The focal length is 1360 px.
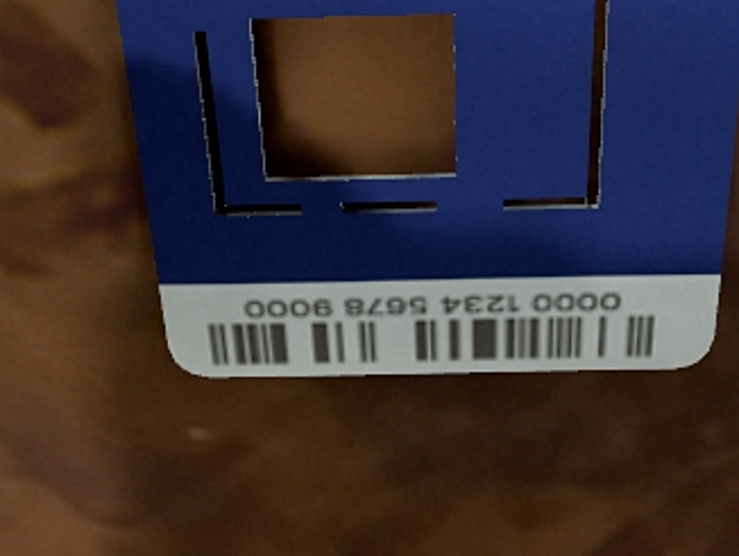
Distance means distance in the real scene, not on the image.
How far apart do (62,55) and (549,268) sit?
40 millimetres

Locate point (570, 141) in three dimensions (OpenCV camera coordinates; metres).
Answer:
(0.015, -0.010, 0.101)

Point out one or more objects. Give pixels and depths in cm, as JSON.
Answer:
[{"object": "blue chip card", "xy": [624, 250], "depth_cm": 10.5}]

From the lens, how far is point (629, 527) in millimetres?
121

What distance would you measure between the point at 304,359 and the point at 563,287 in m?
0.022

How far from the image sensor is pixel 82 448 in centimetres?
12.0

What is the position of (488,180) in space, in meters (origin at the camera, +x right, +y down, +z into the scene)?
(0.009, -0.007, 0.103)

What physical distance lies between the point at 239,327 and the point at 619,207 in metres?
0.032

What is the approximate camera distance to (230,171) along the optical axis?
0.103 meters

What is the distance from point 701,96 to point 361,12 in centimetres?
2.5

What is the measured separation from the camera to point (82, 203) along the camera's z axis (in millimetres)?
109

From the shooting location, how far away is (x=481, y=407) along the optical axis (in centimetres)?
11.6

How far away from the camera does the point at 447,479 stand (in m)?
0.120

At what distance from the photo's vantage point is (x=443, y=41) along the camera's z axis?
10.1 cm

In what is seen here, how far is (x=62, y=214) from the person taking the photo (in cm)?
10.9
